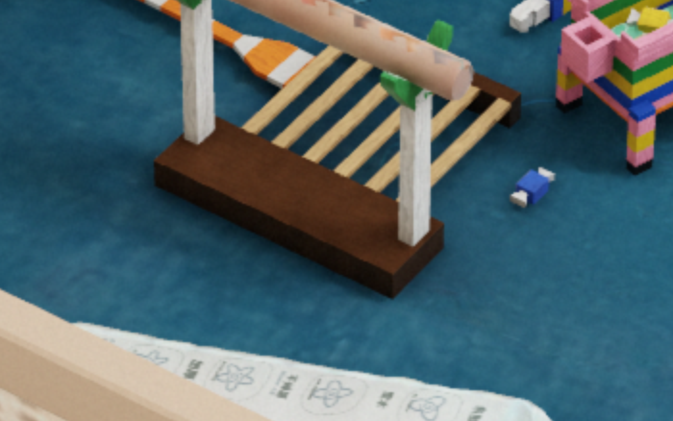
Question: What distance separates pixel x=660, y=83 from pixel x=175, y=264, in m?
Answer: 0.36 m

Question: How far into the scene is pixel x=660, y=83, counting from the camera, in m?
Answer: 3.31 m

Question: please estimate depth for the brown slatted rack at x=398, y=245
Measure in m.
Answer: 3.25 m

